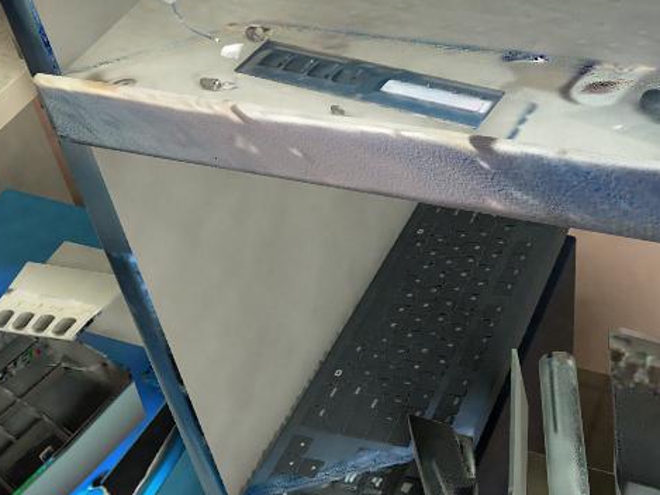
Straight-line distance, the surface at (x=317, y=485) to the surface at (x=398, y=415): 8.4 cm.
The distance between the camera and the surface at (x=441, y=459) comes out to 72.6 cm.
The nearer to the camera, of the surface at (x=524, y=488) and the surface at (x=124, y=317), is the surface at (x=524, y=488).
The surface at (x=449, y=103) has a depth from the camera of 46.5 cm.
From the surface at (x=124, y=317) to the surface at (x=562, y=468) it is 41.0 cm.
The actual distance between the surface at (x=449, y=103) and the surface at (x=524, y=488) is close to 37.6 cm.
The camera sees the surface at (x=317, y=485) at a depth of 78.2 cm.
